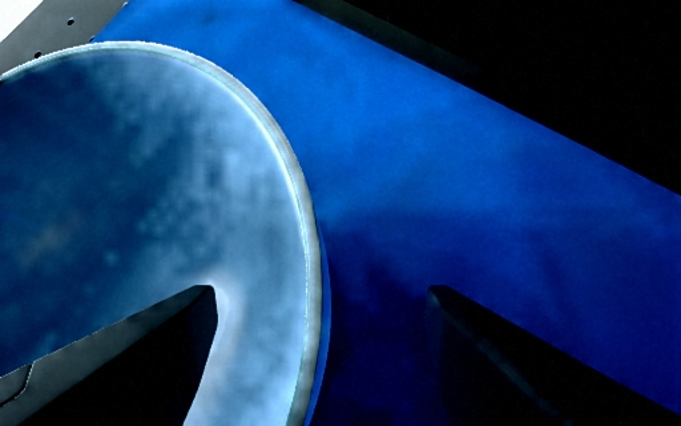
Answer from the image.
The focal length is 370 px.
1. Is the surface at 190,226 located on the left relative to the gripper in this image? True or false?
true
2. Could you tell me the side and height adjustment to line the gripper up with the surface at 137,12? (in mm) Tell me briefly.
119 mm to the left and 92 mm up, roughly.
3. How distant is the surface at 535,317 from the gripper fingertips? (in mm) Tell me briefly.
Something like 83 mm.
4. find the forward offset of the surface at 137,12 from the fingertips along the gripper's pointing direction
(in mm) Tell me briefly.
Estimated 178 mm.
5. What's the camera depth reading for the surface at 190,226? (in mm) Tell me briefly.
Somewhere near 156 mm.
